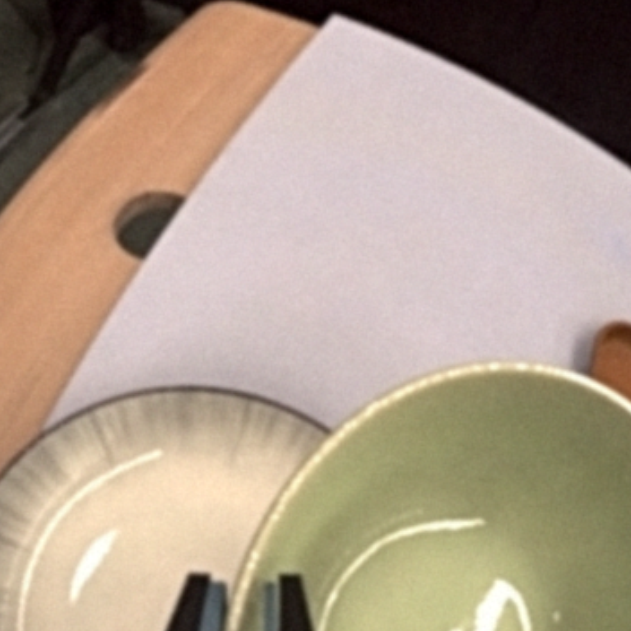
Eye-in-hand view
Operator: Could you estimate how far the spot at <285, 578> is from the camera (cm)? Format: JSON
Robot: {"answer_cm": 9.0}
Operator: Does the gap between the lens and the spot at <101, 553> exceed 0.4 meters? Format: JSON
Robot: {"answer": false}
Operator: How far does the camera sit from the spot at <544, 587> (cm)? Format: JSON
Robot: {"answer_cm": 14.1}
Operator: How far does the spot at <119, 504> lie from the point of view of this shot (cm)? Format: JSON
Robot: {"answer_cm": 19.9}
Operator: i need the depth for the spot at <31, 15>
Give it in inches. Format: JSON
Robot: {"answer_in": 53.3}
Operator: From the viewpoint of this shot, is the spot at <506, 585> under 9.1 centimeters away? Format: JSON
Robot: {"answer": false}
